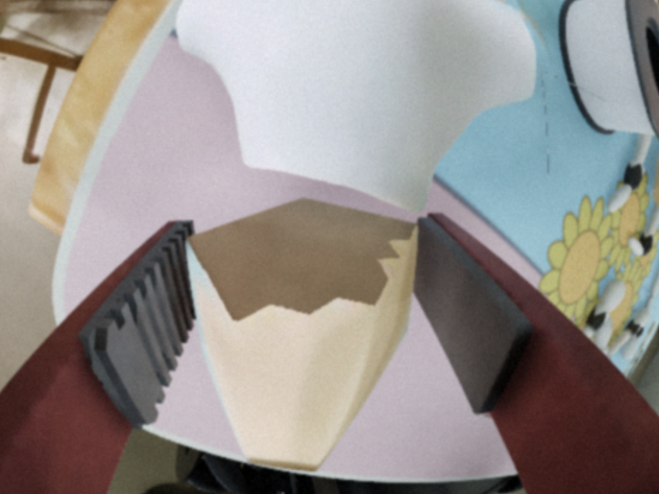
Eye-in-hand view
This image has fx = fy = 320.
What's the straight-line gap from fingertip to the spool located at (600, 48)?
16.6 cm
